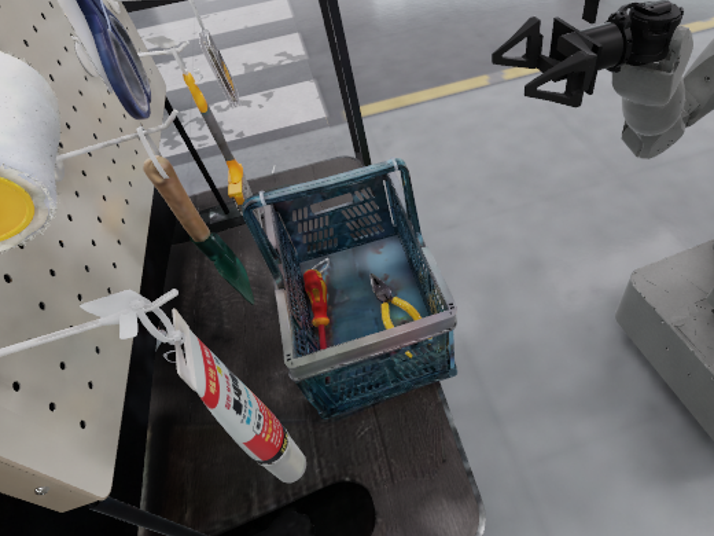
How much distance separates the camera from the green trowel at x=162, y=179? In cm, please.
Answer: About 39.1 cm.
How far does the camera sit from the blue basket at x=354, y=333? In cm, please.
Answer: About 68.9 cm from the camera.
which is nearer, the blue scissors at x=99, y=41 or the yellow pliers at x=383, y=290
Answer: I'd say the blue scissors.
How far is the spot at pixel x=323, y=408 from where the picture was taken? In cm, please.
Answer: It's roughly 60.1 cm from the lens.
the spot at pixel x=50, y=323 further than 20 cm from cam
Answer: yep
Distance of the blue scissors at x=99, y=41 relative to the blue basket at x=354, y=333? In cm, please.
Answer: Approximately 47.9 cm.
